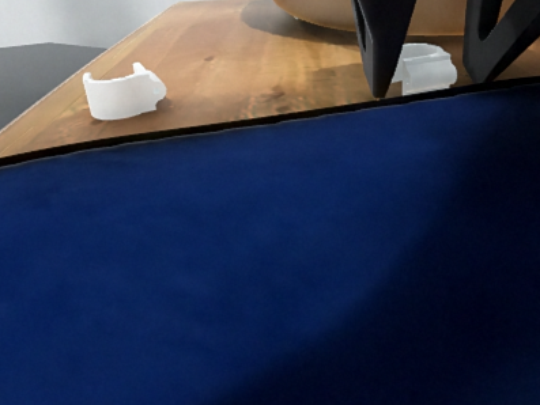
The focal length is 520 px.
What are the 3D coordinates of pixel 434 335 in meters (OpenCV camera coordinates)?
(0.020, 0.016, 0.064)

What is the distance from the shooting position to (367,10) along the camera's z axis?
0.109m

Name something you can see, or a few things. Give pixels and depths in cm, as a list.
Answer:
- white clip (113, 103): 15.8 cm

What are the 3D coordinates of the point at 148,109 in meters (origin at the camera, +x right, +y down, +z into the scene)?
(-0.037, -0.030, 0.164)

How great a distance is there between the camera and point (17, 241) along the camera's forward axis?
8.9cm

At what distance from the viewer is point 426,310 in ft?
0.223

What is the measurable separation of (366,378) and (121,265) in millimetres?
40

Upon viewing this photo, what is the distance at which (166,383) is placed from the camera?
0.208ft

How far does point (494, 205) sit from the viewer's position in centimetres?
8.6

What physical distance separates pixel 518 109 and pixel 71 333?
0.109 meters

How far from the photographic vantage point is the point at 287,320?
0.069 meters

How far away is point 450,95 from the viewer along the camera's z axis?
0.458ft

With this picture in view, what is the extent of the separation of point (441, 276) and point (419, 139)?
44 mm

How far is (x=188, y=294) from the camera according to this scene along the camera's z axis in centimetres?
7.5

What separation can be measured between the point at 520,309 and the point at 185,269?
0.046 metres
